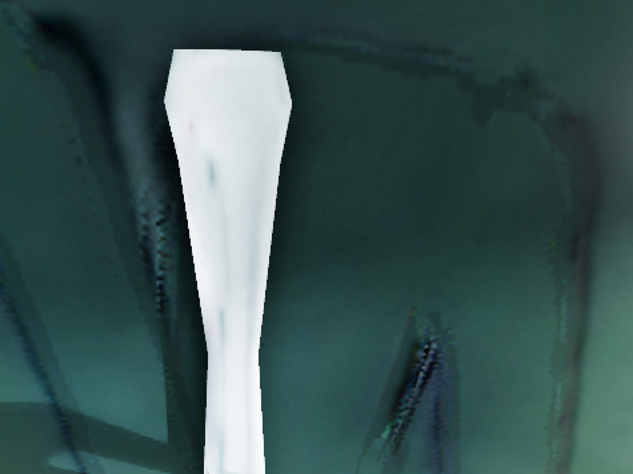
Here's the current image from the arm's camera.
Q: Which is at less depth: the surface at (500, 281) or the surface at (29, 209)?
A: the surface at (29, 209)
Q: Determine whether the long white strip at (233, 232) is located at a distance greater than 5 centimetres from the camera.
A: yes
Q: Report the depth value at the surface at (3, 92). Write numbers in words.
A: six centimetres
